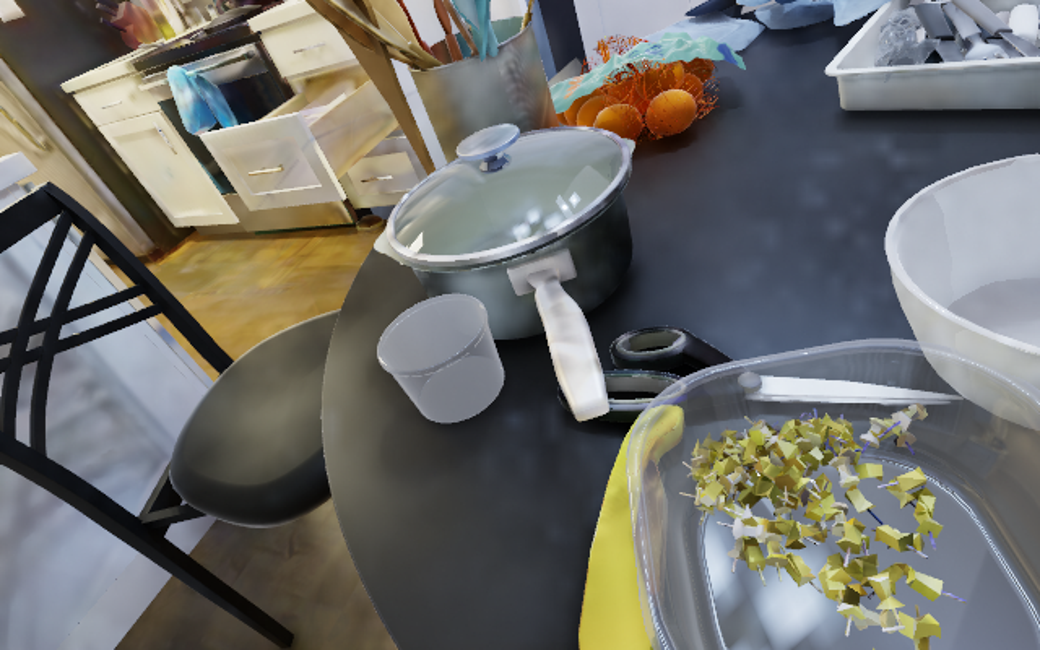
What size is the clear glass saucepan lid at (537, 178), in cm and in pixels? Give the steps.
True size ≈ 20.0 cm
Opposite edges: (387, 229), (628, 148)
Size in the image = √((628 − 387)² + (229 − 148)²) = 254 px
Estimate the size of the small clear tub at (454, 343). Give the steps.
True size ≈ 9.0 cm
Opposite edges: (421, 302), (460, 420)
Size in the image = √((460 − 421)² + (420 − 302)²) = 124 px
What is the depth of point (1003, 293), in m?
0.328
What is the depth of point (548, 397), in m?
0.390
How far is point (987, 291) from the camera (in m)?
0.330
